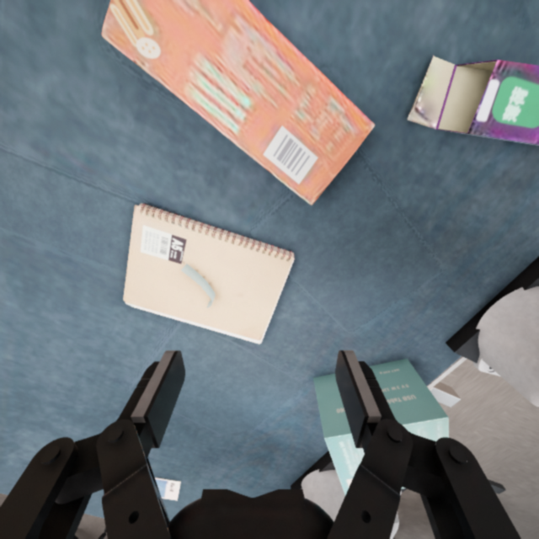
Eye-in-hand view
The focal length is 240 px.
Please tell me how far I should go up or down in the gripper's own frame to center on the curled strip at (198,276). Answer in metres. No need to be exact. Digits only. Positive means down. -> 0.05
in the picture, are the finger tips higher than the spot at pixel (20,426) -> Yes.
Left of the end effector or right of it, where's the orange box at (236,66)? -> left
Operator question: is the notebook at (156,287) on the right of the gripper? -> No.
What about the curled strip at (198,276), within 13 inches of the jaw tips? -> Yes.
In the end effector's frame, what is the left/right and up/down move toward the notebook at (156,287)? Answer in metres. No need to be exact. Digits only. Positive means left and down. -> (0.15, 0.07)
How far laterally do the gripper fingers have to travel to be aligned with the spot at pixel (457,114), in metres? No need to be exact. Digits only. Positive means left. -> -0.21
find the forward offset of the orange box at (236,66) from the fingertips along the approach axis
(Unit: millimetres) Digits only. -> 154
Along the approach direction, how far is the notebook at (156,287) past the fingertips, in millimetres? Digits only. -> 187
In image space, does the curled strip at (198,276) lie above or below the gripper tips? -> Above.
